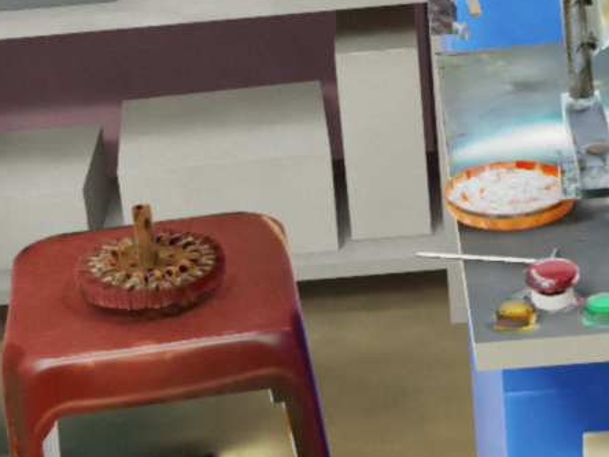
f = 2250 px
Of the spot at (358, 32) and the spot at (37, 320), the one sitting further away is the spot at (358, 32).
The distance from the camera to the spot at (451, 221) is 10.9 ft.
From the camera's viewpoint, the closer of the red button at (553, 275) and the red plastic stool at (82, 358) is the red button.
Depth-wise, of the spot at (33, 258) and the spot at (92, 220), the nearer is the spot at (33, 258).
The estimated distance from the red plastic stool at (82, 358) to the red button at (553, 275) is 2.6 ft.
